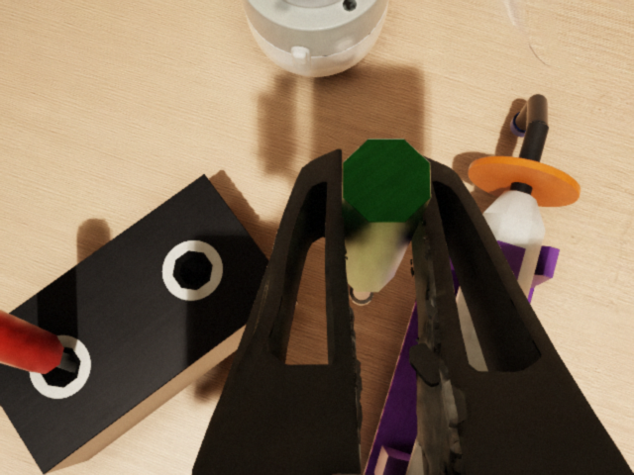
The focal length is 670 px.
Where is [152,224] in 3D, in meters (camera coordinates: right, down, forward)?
(-0.055, -0.004, 0.223)

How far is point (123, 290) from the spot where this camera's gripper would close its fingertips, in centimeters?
12.6

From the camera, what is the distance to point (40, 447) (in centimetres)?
20.9

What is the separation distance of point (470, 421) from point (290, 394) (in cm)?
1.9

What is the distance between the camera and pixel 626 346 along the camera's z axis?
9.69 inches

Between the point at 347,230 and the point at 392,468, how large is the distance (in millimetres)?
122

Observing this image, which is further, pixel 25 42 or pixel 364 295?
pixel 25 42

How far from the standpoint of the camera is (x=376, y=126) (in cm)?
26.8

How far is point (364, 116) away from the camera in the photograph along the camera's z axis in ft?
0.882

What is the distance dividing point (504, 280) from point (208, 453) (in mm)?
45

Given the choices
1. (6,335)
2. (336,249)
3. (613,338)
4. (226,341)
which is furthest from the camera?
(613,338)

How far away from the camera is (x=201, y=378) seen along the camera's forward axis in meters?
0.250

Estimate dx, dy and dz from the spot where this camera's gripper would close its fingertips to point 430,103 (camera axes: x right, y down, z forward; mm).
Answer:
(35, -43, 148)

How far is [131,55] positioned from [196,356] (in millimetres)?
137

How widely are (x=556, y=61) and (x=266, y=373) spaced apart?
237 millimetres

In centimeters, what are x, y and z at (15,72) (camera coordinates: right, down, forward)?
(-12.6, -6.9, 27.9)

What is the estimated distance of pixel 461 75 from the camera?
0.271 m

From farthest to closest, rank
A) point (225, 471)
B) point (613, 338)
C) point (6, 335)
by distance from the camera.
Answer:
point (613, 338), point (6, 335), point (225, 471)

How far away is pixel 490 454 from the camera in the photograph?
0.218ft

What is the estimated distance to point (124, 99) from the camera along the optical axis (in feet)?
0.901

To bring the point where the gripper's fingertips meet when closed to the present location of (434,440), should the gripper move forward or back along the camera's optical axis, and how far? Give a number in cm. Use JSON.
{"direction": "back", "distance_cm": 4.3}

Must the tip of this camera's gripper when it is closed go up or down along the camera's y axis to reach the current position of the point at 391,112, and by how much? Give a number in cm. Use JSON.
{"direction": "up", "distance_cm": 3.9}

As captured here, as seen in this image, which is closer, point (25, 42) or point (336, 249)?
point (336, 249)

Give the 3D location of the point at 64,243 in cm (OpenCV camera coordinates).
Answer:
(-9.9, 0.3, 26.3)

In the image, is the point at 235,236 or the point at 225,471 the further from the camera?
the point at 235,236

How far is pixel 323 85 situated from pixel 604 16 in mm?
119

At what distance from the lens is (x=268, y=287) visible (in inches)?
3.45
